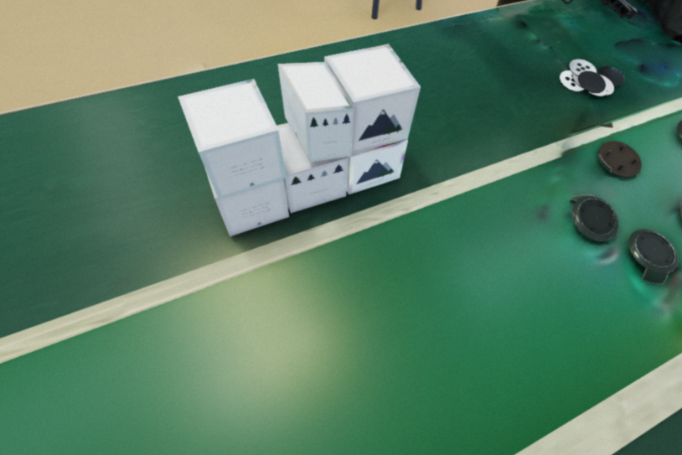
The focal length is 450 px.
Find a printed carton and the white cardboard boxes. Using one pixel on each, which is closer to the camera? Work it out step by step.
Printed carton: at (254, 161), depth ≈ 59.3 cm
White cardboard boxes: at (256, 209), depth ≈ 69.0 cm
Compare the depths: 59.3 < 69.0
Closer: printed carton
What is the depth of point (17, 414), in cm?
56.0
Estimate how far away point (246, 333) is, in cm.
64.3
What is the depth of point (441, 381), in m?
0.64
